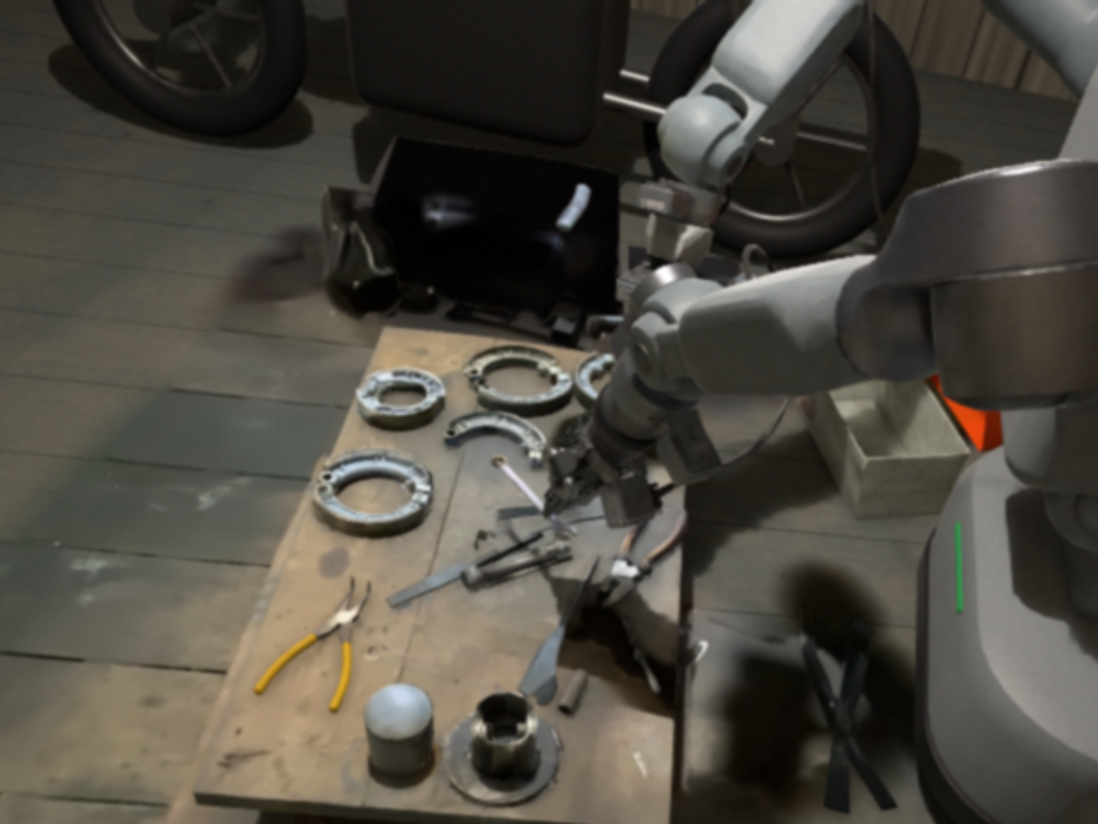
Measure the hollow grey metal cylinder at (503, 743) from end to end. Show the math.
True span: about 8.0 cm
Edge pixels: (503, 691), (503, 781)
Apparent span = 781 - 691 = 90 px
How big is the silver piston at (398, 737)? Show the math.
True span: about 8.0 cm
Edge pixels: (398, 684), (398, 774)
Apparent span = 774 - 684 = 90 px
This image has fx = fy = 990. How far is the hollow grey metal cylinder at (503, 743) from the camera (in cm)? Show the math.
Depth = focal length * true span / apparent span = 990 * 8.0 / 90 = 88.0 cm
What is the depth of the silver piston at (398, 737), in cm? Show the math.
Depth = focal length * true span / apparent span = 990 * 8.0 / 90 = 88.0 cm
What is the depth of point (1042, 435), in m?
0.97
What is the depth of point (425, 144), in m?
1.75
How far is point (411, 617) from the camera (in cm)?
102.0
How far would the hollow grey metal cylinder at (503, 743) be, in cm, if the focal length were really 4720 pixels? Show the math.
Depth = focal length * true span / apparent span = 4720 * 8.0 / 90 = 419.6 cm
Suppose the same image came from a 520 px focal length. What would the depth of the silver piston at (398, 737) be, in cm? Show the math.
Depth = focal length * true span / apparent span = 520 * 8.0 / 90 = 46.2 cm
